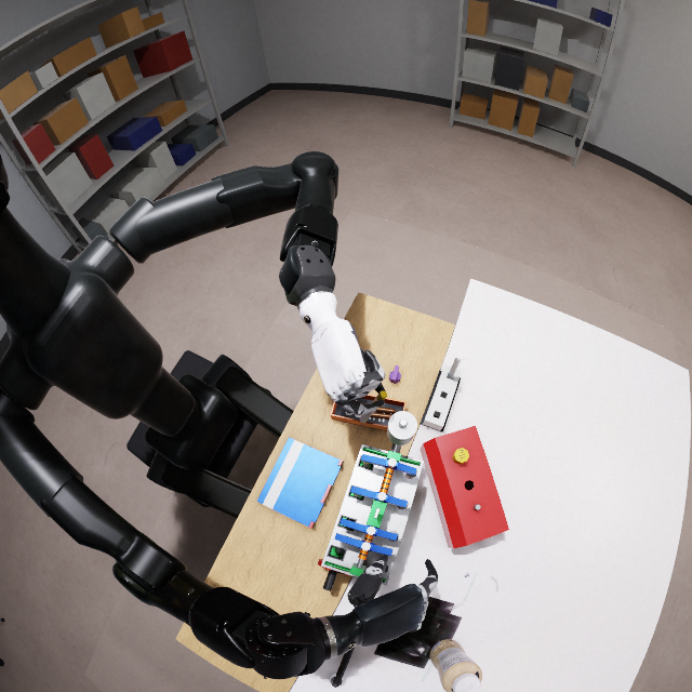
1. Which is nearer in depth, the point at column 390, row 612 or the cover at column 439, row 457?
point at column 390, row 612
2. Give the depth of the engine at column 389, row 505 relative to the camera. Measure in millimetres. Number only.
516
3. Estimate depth: the point at column 590, row 633. Measure in millimetres. Number only.
435
4. How far does the point at column 504, row 267 lie from the point of view of this shot, in millimetres? Number only.
1868
5. What's the range from the camera to the point at column 304, row 424, in millimetres? Number only.
731
6. How far is it from the cover at column 439, row 457 over to the point at column 390, row 612, in millimetres? Number only.
327
7. From the camera's viewpoint, is the point at column 331, row 271 closer in than the point at column 193, row 688? (Y/N)
Y
8. How far are the point at column 88, row 566 and the point at column 304, row 424 from each other, in millimetres? Number only.
1583
